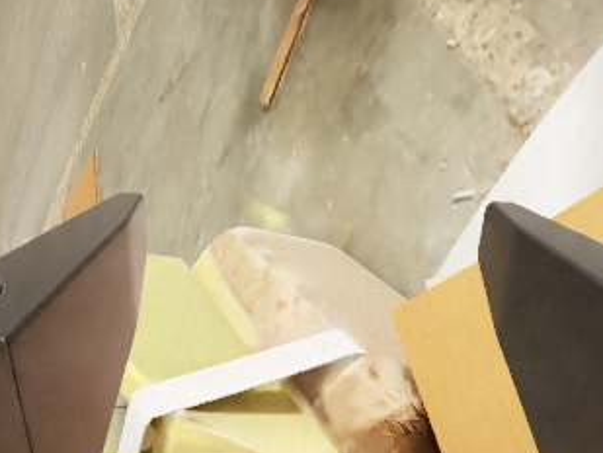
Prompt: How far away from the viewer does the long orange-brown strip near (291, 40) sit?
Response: 62.7 cm

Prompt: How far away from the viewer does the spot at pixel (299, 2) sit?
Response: 62.5 cm

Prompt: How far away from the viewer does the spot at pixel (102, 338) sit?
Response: 8.6 cm

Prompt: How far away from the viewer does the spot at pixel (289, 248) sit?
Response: 47.1 cm

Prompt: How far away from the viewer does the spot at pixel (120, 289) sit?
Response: 9.2 cm

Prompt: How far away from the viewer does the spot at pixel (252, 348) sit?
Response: 39.5 cm

